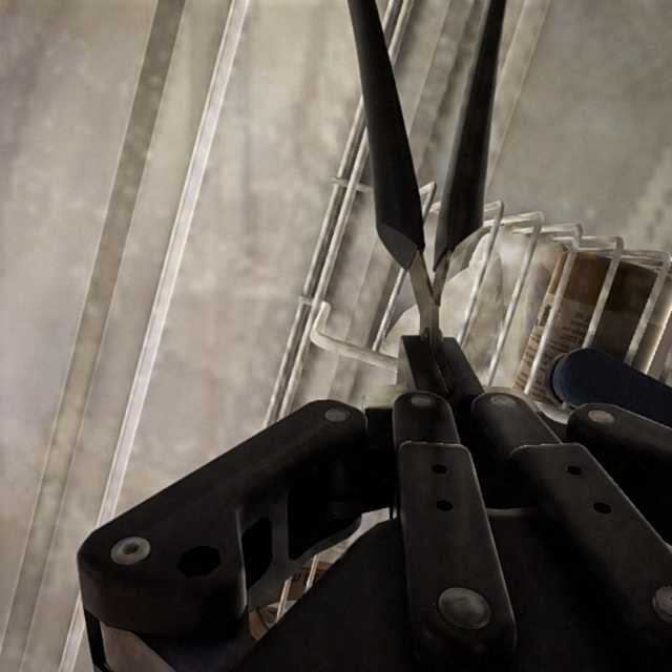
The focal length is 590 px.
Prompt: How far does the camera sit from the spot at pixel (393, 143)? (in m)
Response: It's about 0.165 m away.

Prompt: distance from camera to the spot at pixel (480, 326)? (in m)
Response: Looks like 0.282 m.

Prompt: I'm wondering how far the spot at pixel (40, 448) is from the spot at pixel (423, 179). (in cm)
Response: Roughly 27.2 cm.

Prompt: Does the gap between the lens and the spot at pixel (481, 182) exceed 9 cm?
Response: Yes

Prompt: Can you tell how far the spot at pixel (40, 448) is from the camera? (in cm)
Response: I'd estimate 35.1 cm.

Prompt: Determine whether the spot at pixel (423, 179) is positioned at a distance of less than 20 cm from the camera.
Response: No

